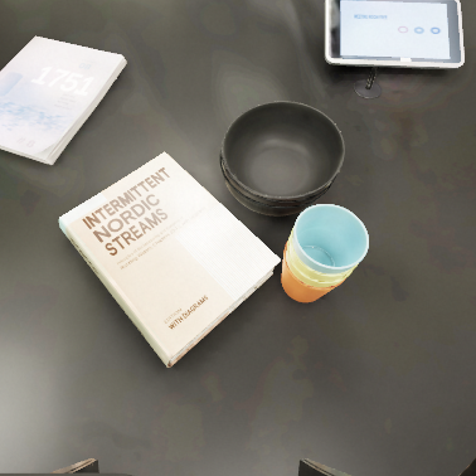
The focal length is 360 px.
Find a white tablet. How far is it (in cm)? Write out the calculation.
Position in the image: (359, 24)
Edge pixels: (324, 28), (462, 33)
Apparent size = √((462 − 324)² + (33 − 28)²) = 138 px
Physical size ≈ 26.9 cm
Distance from the camera = focal length × physical size ÷ apparent size = 360 × 26.9 ÷ 138 = 70.2 cm
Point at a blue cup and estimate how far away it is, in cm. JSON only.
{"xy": [323, 229], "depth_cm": 43.9}
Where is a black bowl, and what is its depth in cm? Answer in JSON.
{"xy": [278, 151], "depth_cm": 58.6}
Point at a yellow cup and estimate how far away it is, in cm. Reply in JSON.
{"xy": [294, 267], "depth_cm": 40.9}
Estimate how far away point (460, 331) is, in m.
0.47
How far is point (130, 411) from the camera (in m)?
0.42
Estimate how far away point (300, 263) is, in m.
0.39
